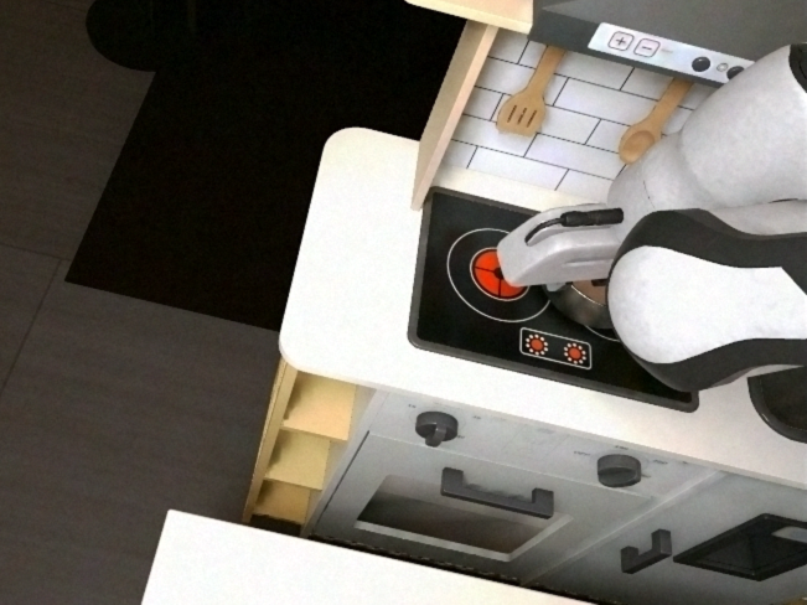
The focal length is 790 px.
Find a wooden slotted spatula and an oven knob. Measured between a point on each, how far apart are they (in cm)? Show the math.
Wooden slotted spatula: at (547, 62), depth ≈ 69.4 cm
Oven knob: at (620, 468), depth ≈ 73.6 cm
Offset across the image ≈ 37.4 cm
Depth offset = 73.6 - 69.4 = 4.2 cm
Distance = √(offset across the image² + depth offset²) = √(37.4² + 4.2²) = 37.6 cm
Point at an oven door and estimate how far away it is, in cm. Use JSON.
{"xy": [489, 516], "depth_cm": 96.0}
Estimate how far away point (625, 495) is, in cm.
81.4
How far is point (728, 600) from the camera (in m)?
1.030
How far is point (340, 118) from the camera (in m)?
1.620
